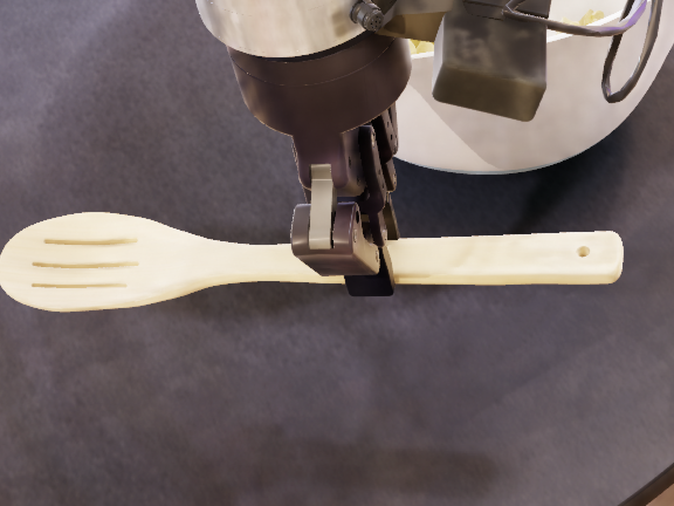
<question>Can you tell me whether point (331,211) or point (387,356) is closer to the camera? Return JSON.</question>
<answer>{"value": "point (331,211)"}</answer>
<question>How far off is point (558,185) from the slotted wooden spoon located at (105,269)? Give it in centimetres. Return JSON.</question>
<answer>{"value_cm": 28.2}</answer>
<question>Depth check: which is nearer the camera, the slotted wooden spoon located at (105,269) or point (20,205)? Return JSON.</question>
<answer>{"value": "slotted wooden spoon located at (105,269)"}</answer>
